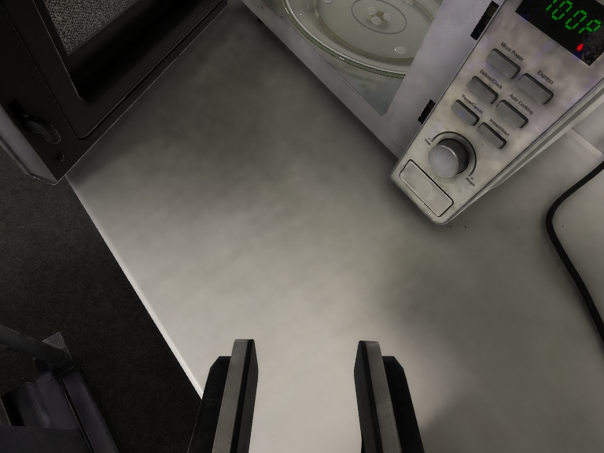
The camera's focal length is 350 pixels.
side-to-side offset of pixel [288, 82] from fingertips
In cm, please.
left 2.1
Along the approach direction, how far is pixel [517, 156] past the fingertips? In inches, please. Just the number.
6.5
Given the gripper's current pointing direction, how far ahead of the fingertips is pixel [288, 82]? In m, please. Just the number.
0.388
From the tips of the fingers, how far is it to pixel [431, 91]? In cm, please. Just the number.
28.4
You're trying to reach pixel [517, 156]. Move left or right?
right
